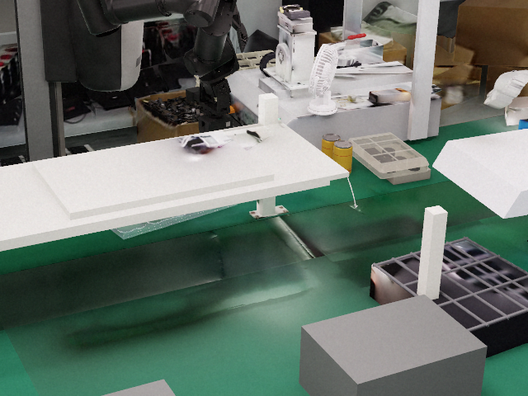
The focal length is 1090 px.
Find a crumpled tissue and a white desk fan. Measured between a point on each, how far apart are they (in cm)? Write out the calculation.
Crumpled tissue: at (507, 89), depth ≈ 349.9 cm
White desk fan: at (321, 84), depth ≈ 327.0 cm
Gap across the image ≈ 61.3 cm
Depth gap = 349.9 - 327.0 = 22.9 cm
Straight-line distance = √(gap across the image² + depth gap²) = √(61.3² + 22.9²) = 65.4 cm
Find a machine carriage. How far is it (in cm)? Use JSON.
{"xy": [298, 52], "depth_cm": 333.2}
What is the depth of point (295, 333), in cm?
243.3
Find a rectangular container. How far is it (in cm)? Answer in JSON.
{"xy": [386, 155], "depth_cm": 316.5}
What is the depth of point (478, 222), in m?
2.948
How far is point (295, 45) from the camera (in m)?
3.319
